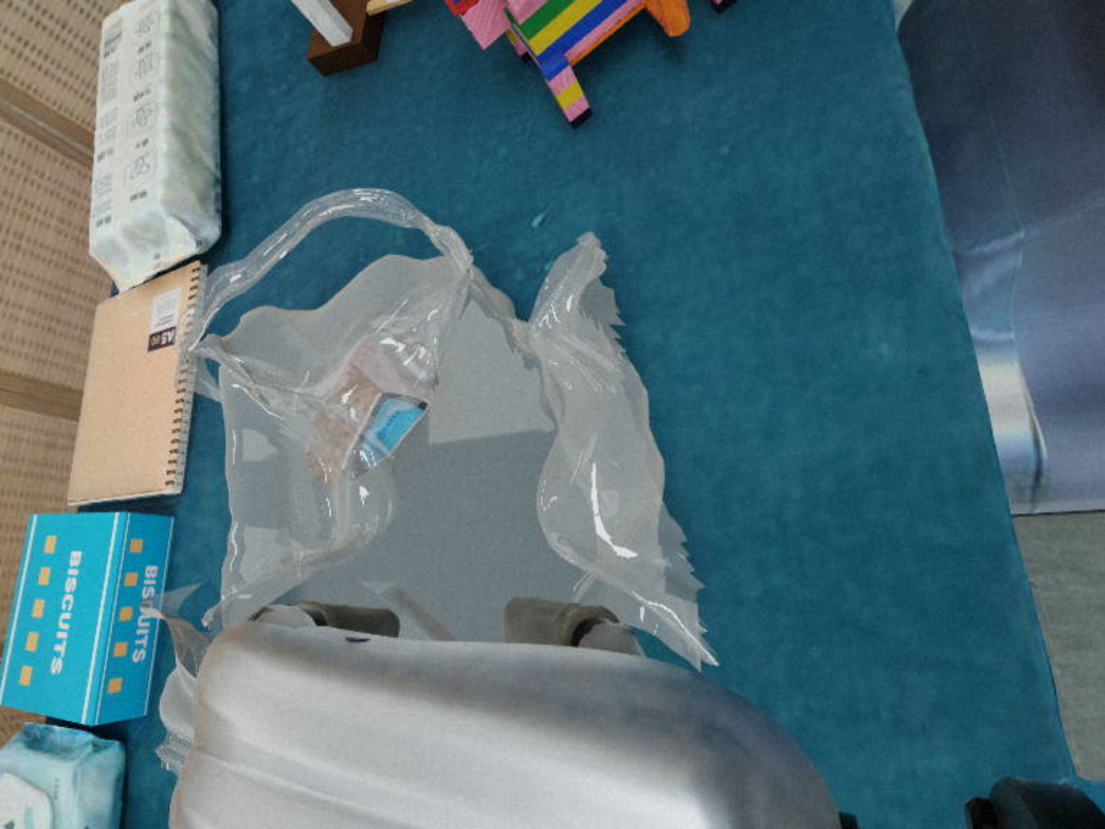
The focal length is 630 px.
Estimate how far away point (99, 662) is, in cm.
48.0
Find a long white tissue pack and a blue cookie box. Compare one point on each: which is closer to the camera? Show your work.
Long white tissue pack: at (143, 72), depth ~ 61.6 cm
Blue cookie box: at (94, 669), depth ~ 48.1 cm
Comparison: 48.1 < 61.6
Closer: blue cookie box
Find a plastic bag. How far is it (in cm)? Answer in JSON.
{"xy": [499, 472], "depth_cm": 40.9}
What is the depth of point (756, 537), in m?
0.331
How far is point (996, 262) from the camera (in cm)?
52.0
